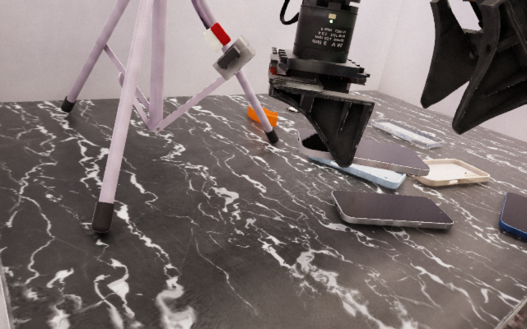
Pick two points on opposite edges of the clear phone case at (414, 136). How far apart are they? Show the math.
Actual size ~ 15.8 cm
Opposite edges: (372, 119), (438, 146)
Size in pixels = sqrt((438 - 372)**2 + (146 - 119)**2) = 71 px
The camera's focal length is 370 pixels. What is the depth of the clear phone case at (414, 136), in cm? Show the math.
Distance from the camera = focal length * actual size / size in pixels = 370 * 15.8 / 71 = 82.3 cm
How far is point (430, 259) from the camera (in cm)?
40.2
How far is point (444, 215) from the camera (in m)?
0.475
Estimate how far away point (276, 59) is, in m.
0.364
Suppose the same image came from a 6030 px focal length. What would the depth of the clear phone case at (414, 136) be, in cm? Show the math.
Distance from the camera = focal length * actual size / size in pixels = 6030 * 15.8 / 71 = 1341.9 cm
